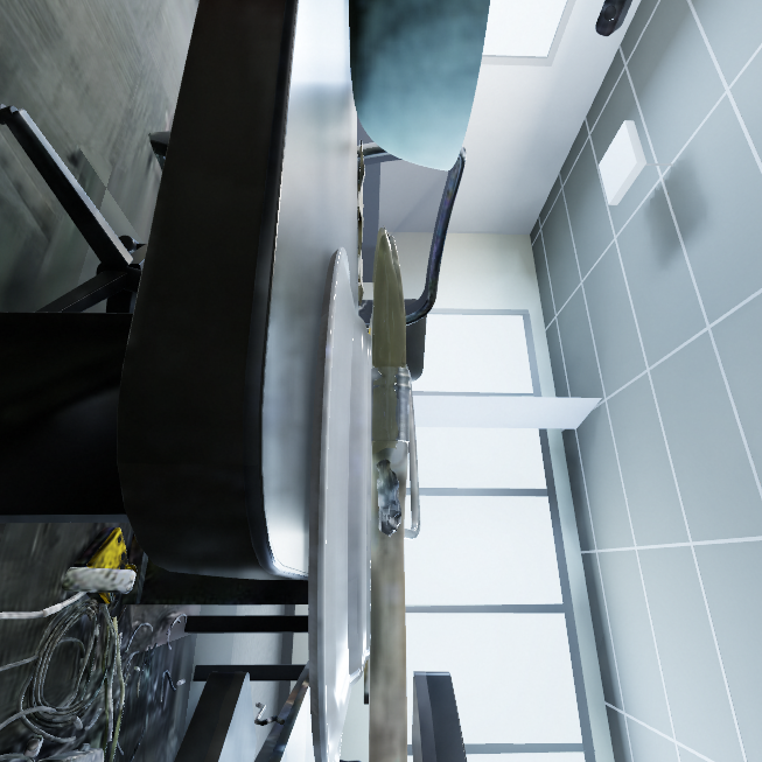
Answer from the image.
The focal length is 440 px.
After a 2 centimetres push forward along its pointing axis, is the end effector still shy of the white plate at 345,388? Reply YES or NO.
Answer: YES
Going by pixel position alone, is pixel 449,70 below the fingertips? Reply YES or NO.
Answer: NO
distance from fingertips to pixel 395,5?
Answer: 28.3 centimetres
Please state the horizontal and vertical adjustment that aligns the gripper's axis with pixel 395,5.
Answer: 1.8 centimetres to the right, 21.2 centimetres up
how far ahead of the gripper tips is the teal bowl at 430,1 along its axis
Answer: 18.1 centimetres
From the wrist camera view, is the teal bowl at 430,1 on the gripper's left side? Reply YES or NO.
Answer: NO
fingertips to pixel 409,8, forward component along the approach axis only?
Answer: 18.5 centimetres
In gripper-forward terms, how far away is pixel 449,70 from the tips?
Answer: 19.2 centimetres
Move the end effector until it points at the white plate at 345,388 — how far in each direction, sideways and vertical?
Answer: 0.1 centimetres to the right, 5.7 centimetres up
